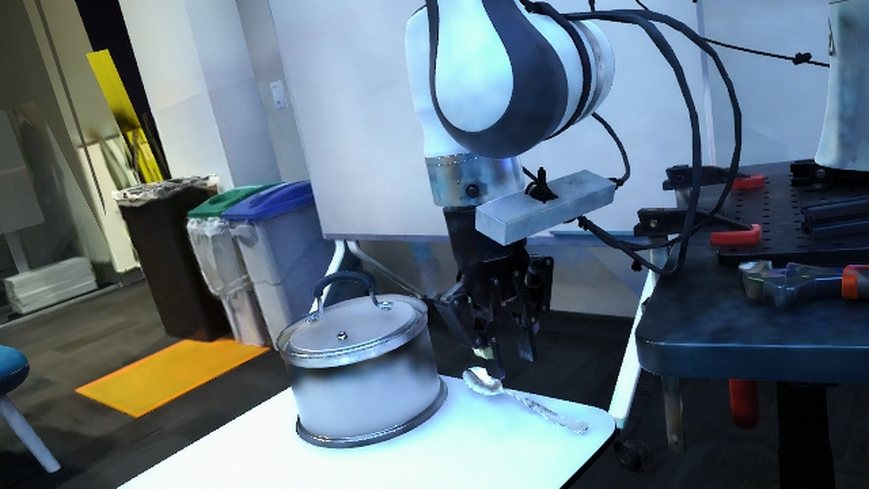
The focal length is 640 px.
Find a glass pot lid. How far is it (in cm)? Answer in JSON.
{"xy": [327, 344], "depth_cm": 63.7}
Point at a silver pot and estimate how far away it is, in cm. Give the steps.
Pixel: (383, 393)
Endpoints: (297, 411), (438, 374)
Size in pixels = sqrt((438 - 297)^2 + (411 - 374)^2) = 146 px
Actual size ≈ 15.4 cm
Distance = focal length * actual size / size in pixels = 640 * 15.4 / 146 = 67.5 cm
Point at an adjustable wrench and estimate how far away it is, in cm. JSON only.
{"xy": [792, 280], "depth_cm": 44.3}
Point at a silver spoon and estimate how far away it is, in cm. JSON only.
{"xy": [471, 379], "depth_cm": 71.2}
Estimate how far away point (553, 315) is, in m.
2.522
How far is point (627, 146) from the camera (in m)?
1.608
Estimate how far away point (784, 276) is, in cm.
44.8
